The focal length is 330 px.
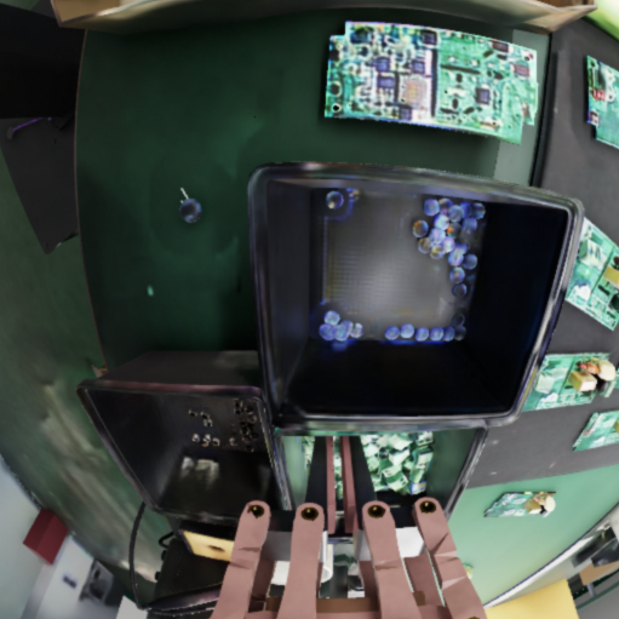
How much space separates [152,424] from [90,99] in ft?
0.639

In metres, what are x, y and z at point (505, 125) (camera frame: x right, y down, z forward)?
(0.078, -0.075, 0.102)

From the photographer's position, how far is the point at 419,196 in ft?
0.448

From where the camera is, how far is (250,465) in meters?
0.208

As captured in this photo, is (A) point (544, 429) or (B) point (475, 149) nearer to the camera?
(B) point (475, 149)

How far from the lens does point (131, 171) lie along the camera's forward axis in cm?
14.1

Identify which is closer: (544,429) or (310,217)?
(310,217)

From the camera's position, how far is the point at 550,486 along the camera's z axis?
0.246 m

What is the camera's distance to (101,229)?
15.5 centimetres

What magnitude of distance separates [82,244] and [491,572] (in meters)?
0.676

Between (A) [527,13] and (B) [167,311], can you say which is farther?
(B) [167,311]

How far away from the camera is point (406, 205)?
0.139m

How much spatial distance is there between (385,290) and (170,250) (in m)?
0.111

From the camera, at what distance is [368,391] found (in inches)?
5.58

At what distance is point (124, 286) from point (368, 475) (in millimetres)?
161

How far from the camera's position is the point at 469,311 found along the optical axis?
0.159 meters

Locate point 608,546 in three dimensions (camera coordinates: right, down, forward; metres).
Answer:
(0.539, 0.428, 0.303)

